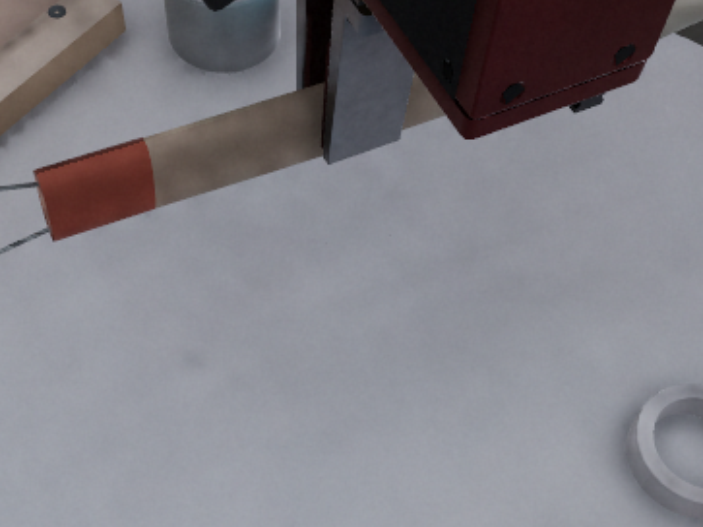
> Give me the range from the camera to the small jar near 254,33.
43.9 cm.
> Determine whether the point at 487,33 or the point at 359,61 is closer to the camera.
The point at 487,33.
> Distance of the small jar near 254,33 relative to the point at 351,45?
17.9 cm.
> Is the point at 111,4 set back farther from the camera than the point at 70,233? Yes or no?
Yes.
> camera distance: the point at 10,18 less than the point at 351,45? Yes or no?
No.
